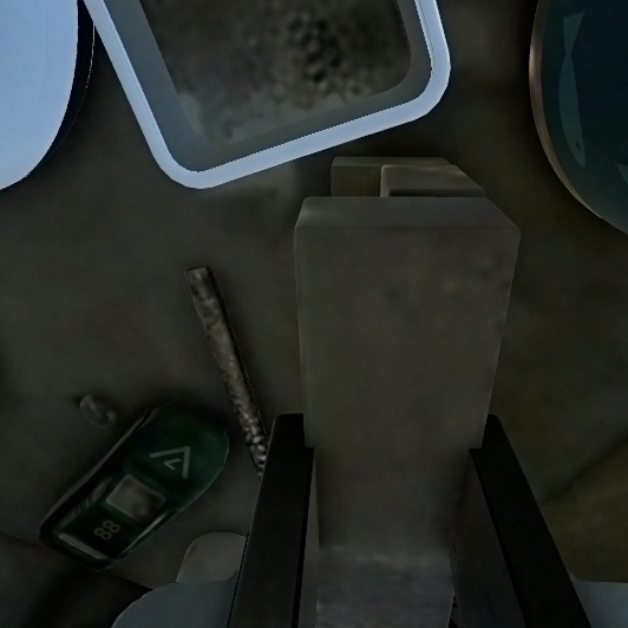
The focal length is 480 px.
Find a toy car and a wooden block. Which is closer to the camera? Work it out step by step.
Toy car: at (113, 515), depth ~ 13.8 cm
Wooden block: at (374, 440), depth ~ 6.5 cm
Compare the depths: 6.5 < 13.8
Answer: wooden block
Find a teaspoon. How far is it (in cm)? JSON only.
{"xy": [207, 303], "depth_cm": 12.1}
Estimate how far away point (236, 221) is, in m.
0.11
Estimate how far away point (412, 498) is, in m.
0.07
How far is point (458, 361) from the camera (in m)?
0.06
